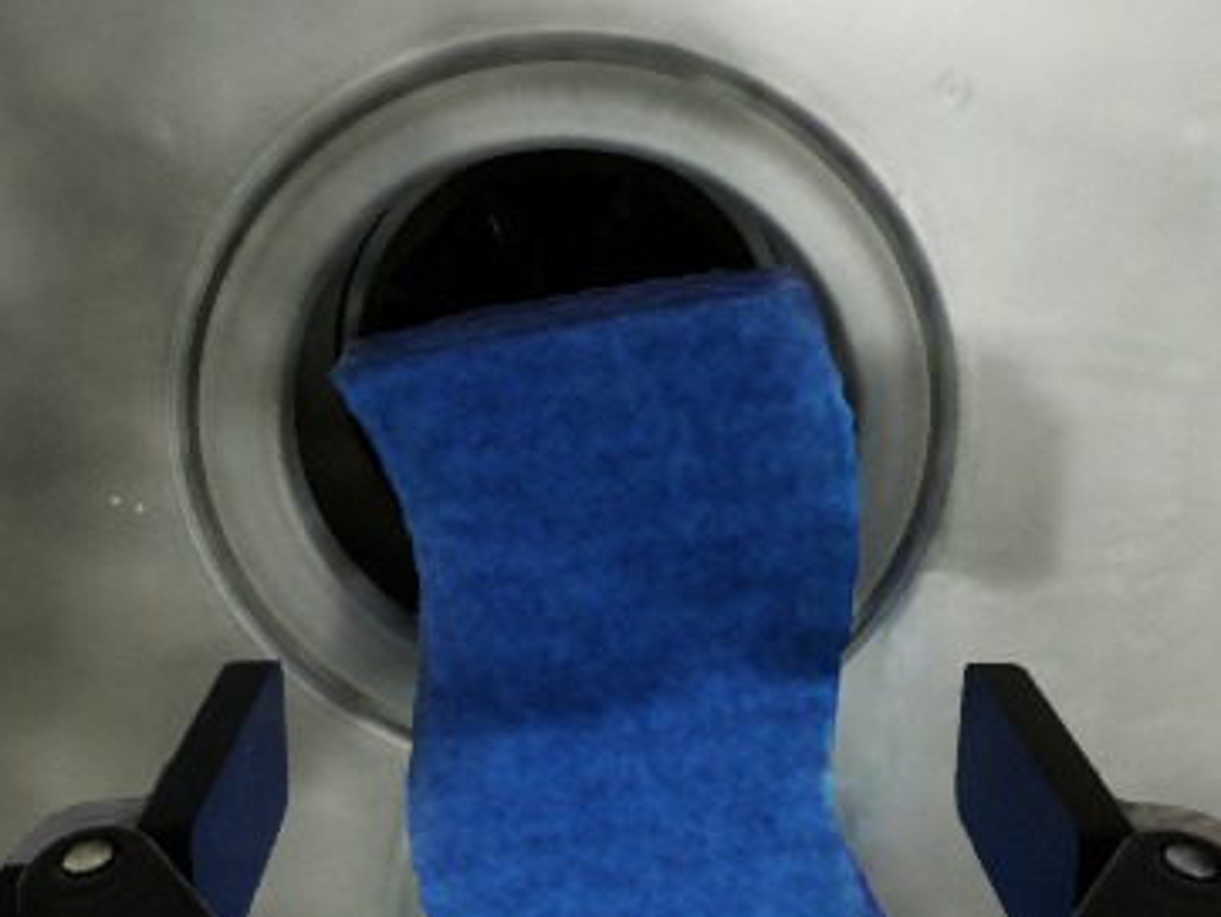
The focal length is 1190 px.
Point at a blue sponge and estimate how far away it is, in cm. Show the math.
Location: (634, 840)
Opposite edges: (416, 698), (848, 630)
Apparent size = √((848 - 416)² + (698 - 630)²) = 437 px
Real size ≈ 6.3 cm
Distance from the camera = focal length × real size / apparent size = 1190 × 6.3 / 437 = 17.2 cm
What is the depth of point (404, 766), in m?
0.200
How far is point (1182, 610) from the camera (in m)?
0.190
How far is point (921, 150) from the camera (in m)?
0.172
